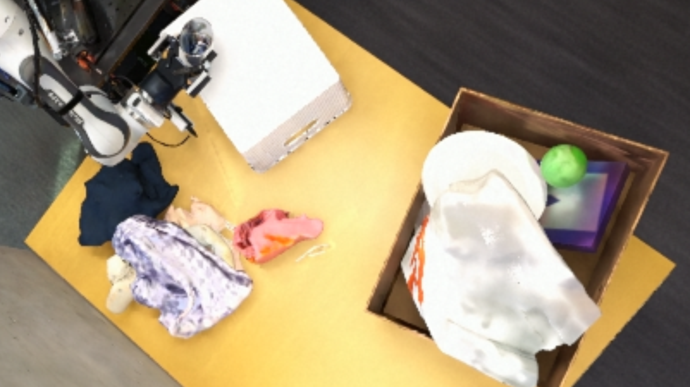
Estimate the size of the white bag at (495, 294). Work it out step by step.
Actual size ≈ 31.3 cm
Edge pixels: (433, 203), (535, 352)
Size in the image = √((535 − 433)² + (352 − 203)²) = 181 px
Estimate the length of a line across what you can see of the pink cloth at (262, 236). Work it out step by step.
Actual size ≈ 18.3 cm
Edge pixels: (236, 249), (306, 215)
Size in the image = √((306 − 236)² + (249 − 215)²) = 78 px
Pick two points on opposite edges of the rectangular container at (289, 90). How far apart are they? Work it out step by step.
Actual size ≈ 27.4 cm
Edge pixels: (205, 104), (306, 29)
Size in the image = √((306 − 205)² + (104 − 29)²) = 126 px
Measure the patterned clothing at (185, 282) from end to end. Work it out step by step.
Actual size ≈ 32.7 cm
Edge pixels: (122, 222), (223, 318)
Size in the image = √((223 − 122)² + (318 − 222)²) = 139 px
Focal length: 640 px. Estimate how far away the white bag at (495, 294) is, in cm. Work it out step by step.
Distance = focal length × actual size / size in the image = 640 × 31.3 / 181 = 110.7 cm
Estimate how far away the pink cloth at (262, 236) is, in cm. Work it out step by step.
Distance = focal length × actual size / size in the image = 640 × 18.3 / 78 = 150.2 cm
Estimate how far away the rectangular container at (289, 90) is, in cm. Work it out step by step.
Distance = focal length × actual size / size in the image = 640 × 27.4 / 126 = 139.2 cm
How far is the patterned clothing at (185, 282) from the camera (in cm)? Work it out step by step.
Distance = focal length × actual size / size in the image = 640 × 32.7 / 139 = 150.6 cm
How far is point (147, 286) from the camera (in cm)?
151.2
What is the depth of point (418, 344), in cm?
146.4
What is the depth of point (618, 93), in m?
2.083
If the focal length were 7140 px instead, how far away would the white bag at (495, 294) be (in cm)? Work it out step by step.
Distance = focal length × actual size / size in the image = 7140 × 31.3 / 181 = 1234.7 cm
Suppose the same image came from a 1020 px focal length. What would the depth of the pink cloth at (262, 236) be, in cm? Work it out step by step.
Distance = focal length × actual size / size in the image = 1020 × 18.3 / 78 = 239.3 cm
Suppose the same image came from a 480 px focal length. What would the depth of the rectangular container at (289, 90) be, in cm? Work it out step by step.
Distance = focal length × actual size / size in the image = 480 × 27.4 / 126 = 104.4 cm
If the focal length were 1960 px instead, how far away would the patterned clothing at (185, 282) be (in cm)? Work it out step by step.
Distance = focal length × actual size / size in the image = 1960 × 32.7 / 139 = 461.1 cm
